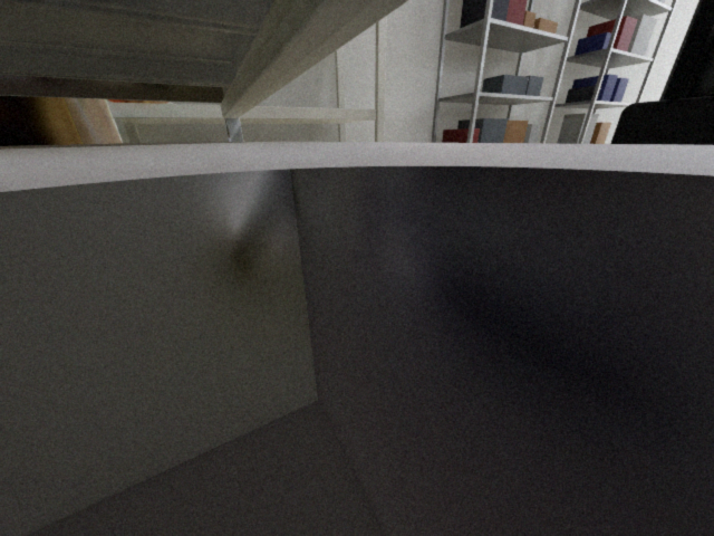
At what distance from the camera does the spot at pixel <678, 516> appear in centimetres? approximately 4.4 centimeters
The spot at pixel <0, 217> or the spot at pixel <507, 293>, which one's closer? the spot at pixel <507, 293>
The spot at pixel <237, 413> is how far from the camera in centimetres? approximately 24.3 centimeters
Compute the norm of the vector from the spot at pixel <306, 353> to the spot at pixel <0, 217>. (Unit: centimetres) approximately 20.5 centimeters
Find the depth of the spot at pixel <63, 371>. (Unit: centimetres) approximately 16.7 centimeters
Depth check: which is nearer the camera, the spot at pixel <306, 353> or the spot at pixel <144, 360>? the spot at pixel <144, 360>
